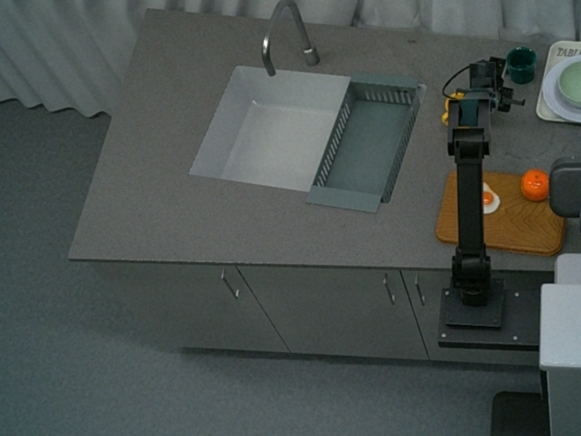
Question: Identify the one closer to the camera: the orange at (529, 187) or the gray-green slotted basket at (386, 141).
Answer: The orange.

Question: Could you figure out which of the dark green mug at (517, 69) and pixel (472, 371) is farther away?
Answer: Pixel (472, 371).

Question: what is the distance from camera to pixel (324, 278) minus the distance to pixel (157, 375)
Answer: -0.70 m.

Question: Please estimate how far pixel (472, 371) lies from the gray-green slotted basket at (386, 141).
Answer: 0.82 m.

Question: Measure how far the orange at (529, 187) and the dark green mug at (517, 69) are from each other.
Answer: 0.38 m.

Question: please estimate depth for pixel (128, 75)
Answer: 2.92 m.

